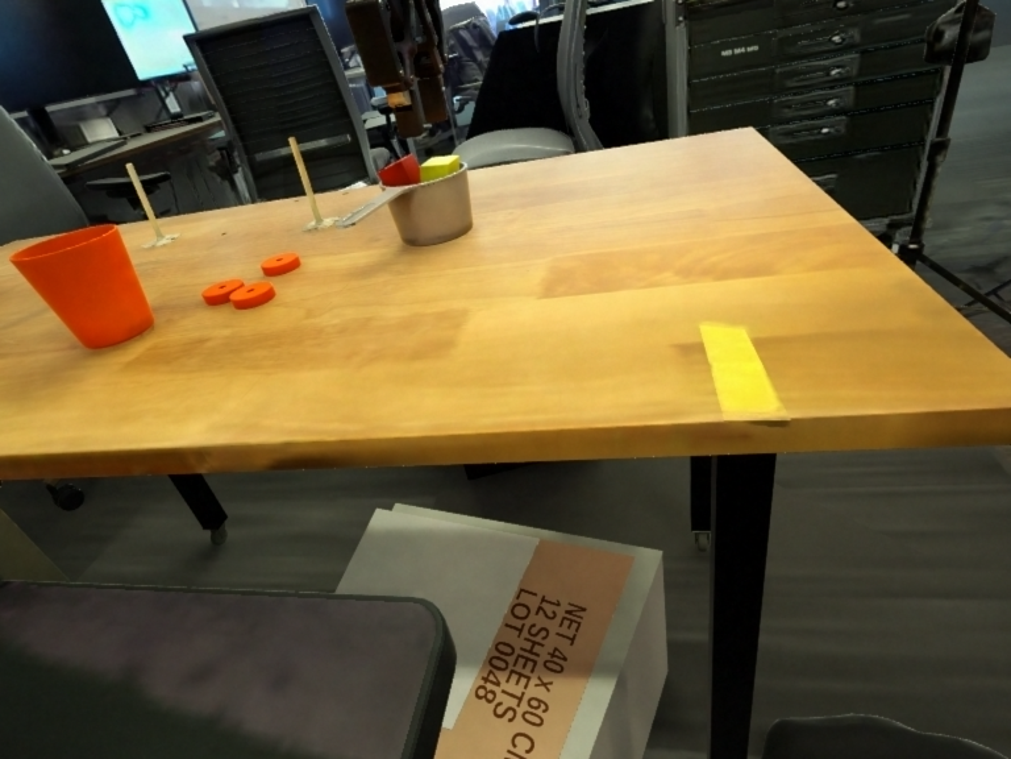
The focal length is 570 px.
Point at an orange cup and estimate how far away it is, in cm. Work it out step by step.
Position in the image: (115, 294)
Edge pixels: (60, 235), (105, 347)
Apparent size = sqrt((105 - 60)^2 + (347 - 235)^2) = 121 px
Real size: about 10.5 cm
Distance = focal length * real size / apparent size = 570 * 10.5 / 121 = 49.5 cm
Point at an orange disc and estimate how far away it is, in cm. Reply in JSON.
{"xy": [262, 293], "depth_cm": 48.9}
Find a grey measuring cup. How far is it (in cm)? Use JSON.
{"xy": [415, 219], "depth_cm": 52.9}
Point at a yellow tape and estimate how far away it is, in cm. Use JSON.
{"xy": [760, 397], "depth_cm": 26.4}
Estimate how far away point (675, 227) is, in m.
0.47
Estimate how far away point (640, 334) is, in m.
0.33
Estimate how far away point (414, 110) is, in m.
0.48
